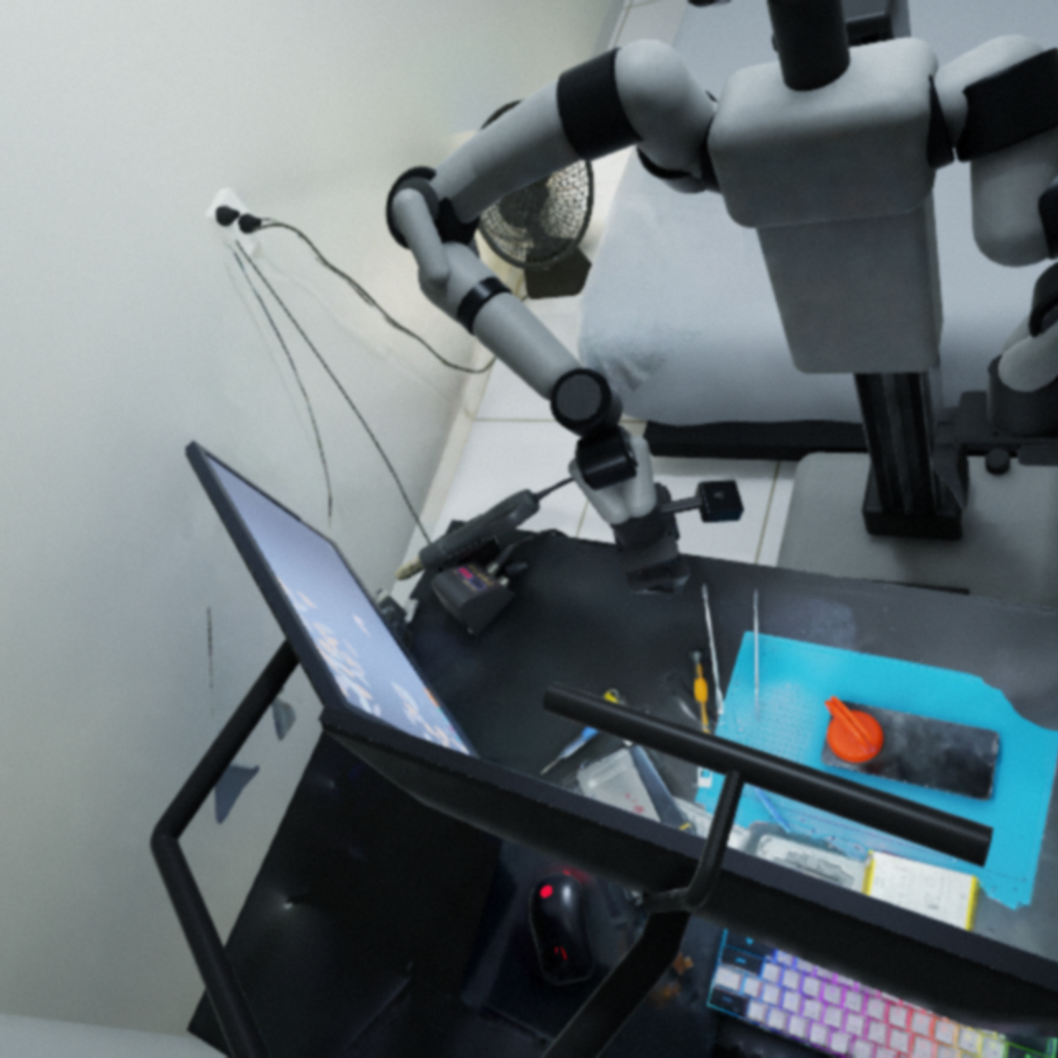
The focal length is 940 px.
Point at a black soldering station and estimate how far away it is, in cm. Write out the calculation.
Position in the image: (475, 602)
Edge pixels: (454, 553), (506, 603)
Size in the image = √((506 − 454)² + (603 − 553)²) = 72 px
Actual size ≈ 10.2 cm
Depth = focal length × actual size / size in the image = 940 × 10.2 / 72 = 133.2 cm
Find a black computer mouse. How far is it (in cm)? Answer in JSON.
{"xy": [567, 905], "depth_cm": 103.8}
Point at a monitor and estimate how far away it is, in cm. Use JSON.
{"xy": [331, 627], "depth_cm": 99.2}
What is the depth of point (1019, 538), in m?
1.601
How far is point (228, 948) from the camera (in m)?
1.238
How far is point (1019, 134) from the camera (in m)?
0.809
